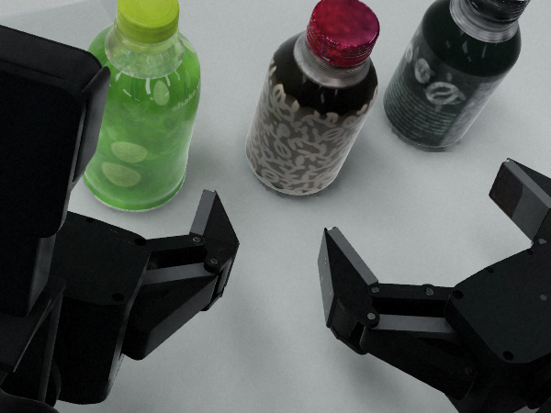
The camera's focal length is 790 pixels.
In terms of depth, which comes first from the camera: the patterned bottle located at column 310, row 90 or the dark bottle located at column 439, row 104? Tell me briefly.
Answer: Pretty sure it's the patterned bottle.
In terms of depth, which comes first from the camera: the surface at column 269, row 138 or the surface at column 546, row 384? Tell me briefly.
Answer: Pretty sure it's the surface at column 546, row 384.
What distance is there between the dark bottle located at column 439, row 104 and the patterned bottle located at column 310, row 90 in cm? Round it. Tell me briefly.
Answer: Somewhere around 12 centimetres.
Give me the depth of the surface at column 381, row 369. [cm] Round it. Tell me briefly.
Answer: Close to 47 centimetres.
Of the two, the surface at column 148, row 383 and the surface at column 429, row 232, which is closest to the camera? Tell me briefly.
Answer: The surface at column 148, row 383 is closer to the camera.
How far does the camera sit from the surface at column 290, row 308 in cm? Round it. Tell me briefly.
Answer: It's about 48 centimetres away.
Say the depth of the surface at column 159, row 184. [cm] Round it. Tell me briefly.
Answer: That's 47 centimetres.
